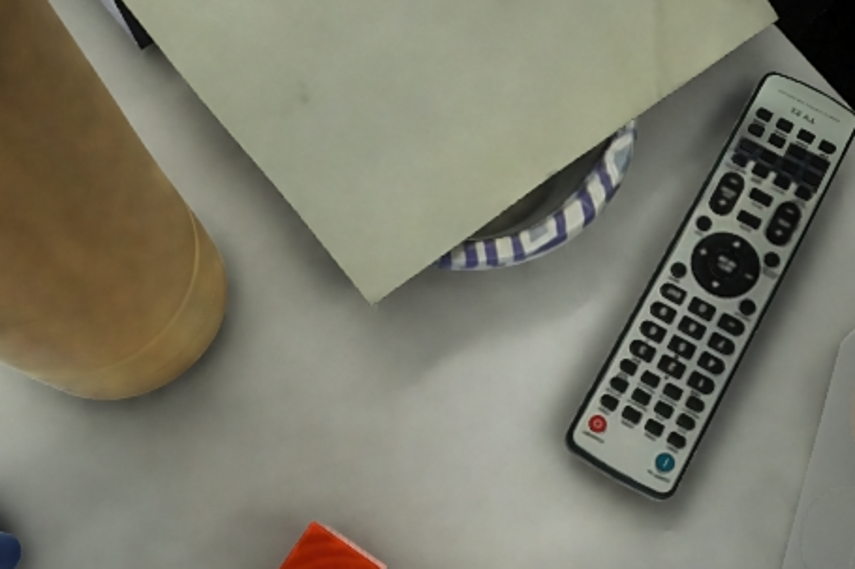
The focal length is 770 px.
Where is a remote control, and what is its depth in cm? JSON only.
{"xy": [701, 282], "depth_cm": 32.8}
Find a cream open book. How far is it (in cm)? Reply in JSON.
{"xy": [506, 38], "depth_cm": 32.7}
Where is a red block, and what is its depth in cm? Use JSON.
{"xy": [314, 568], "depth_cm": 25.9}
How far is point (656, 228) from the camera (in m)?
0.36
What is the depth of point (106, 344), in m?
0.26
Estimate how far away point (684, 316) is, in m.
0.33
